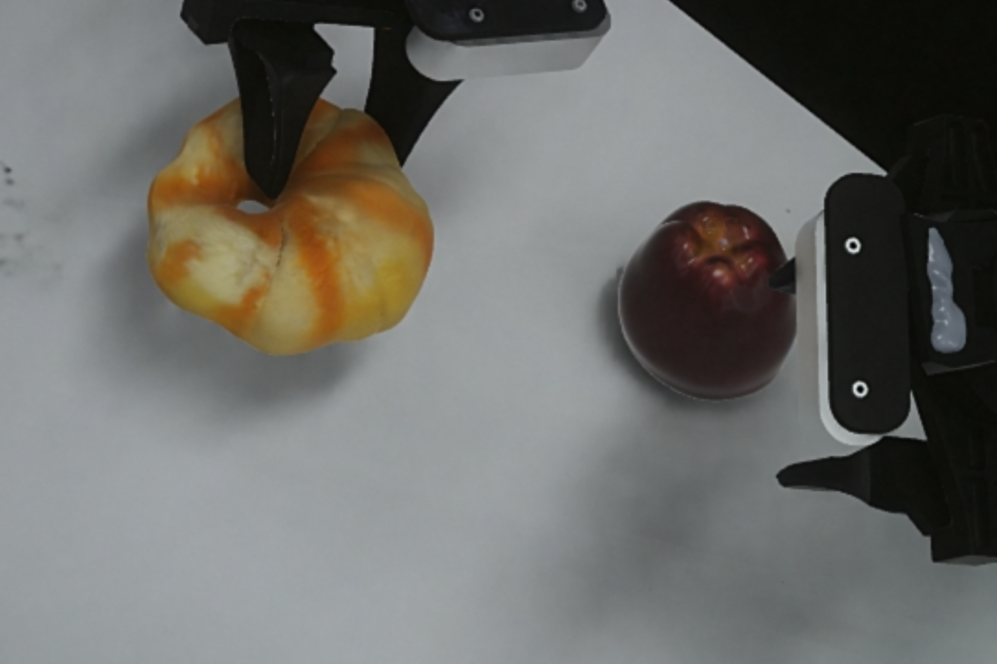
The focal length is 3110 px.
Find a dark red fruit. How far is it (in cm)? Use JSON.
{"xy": [688, 315], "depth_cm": 123.3}
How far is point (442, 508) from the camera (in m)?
1.25
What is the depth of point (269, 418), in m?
1.25
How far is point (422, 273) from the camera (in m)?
1.16
